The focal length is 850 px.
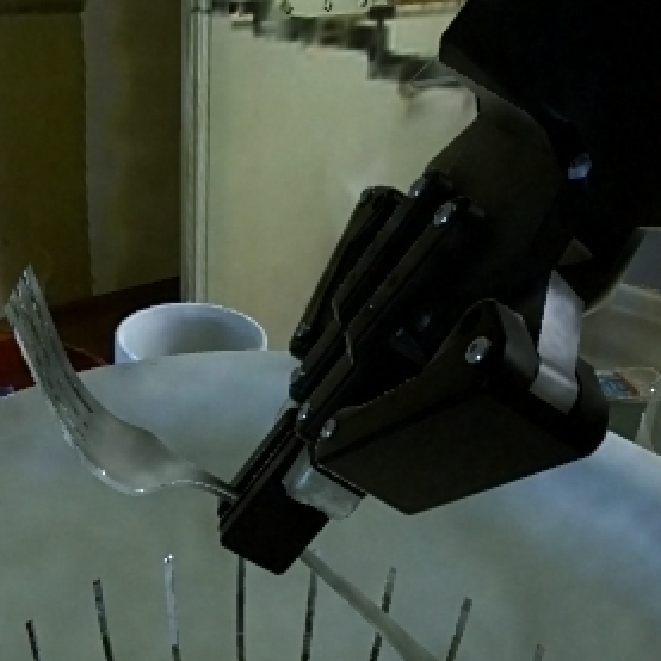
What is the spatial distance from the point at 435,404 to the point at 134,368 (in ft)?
0.522

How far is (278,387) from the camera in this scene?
0.304 meters

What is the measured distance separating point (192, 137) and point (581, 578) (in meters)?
1.894

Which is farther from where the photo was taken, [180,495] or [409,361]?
[180,495]

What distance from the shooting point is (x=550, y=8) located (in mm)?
170

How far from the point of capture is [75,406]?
21.1 centimetres

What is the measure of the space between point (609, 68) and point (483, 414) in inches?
2.63

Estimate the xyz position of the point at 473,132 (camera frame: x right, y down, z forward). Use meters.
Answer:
(0.034, -0.049, 0.222)

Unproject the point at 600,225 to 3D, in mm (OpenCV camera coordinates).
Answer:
(50, -20, 171)

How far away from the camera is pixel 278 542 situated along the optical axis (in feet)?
0.731

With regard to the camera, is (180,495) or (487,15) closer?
(487,15)

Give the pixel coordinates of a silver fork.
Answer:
[132,452]

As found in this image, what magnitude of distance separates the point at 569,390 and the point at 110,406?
17.0 centimetres

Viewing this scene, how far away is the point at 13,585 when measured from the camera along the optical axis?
26.2 centimetres

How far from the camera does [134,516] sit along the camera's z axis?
0.296 m

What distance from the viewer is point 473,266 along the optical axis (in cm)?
18.4

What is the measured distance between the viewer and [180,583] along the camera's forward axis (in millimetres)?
315
